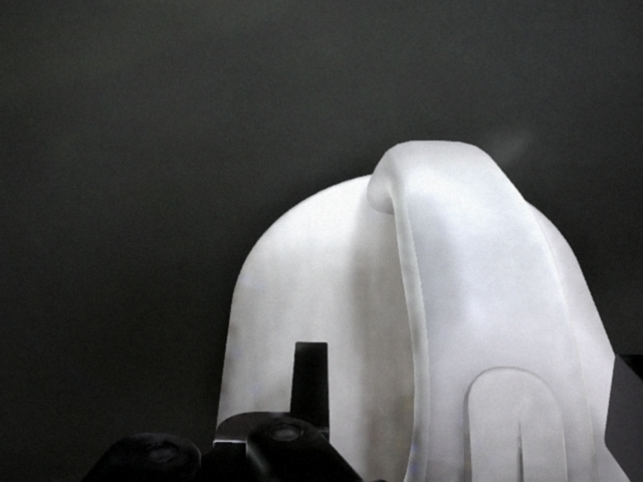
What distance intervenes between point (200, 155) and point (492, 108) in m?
0.097

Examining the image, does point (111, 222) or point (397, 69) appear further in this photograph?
point (111, 222)

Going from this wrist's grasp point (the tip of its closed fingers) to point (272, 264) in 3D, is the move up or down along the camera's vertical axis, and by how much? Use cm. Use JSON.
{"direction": "up", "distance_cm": 2.4}

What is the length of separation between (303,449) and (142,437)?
0.96 inches

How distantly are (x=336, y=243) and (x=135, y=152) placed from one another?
0.078m

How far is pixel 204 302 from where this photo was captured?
29.1cm

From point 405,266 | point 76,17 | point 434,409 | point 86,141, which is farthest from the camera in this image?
point 86,141

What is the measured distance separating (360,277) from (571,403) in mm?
89

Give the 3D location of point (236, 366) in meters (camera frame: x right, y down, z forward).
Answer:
(-0.025, 0.037, 0.225)

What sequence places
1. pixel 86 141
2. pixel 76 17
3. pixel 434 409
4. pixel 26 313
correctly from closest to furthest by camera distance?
pixel 434 409 → pixel 76 17 → pixel 86 141 → pixel 26 313

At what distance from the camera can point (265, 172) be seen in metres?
0.258

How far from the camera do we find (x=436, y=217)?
160 mm

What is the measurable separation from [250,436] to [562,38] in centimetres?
16.8

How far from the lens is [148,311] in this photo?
29.4 cm

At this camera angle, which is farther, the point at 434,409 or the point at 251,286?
the point at 251,286

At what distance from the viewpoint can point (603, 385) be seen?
194mm

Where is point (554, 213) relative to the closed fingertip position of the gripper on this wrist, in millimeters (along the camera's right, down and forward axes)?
(49, -41, 98)

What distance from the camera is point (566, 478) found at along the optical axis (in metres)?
0.122

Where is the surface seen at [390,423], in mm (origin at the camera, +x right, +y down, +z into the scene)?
(15, 40, 168)

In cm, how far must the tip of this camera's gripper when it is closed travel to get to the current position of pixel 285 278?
7.7

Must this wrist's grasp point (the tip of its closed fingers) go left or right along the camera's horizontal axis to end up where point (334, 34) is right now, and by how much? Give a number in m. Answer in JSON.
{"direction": "left", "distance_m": 0.028}

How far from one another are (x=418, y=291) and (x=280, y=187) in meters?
0.125

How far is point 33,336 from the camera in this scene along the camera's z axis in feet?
0.991

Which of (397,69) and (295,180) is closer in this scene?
(397,69)

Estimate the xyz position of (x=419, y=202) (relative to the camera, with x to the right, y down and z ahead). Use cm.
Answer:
(2.1, -0.8, 16.8)

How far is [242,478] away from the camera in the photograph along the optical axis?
0.114 metres

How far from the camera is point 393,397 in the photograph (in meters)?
0.173
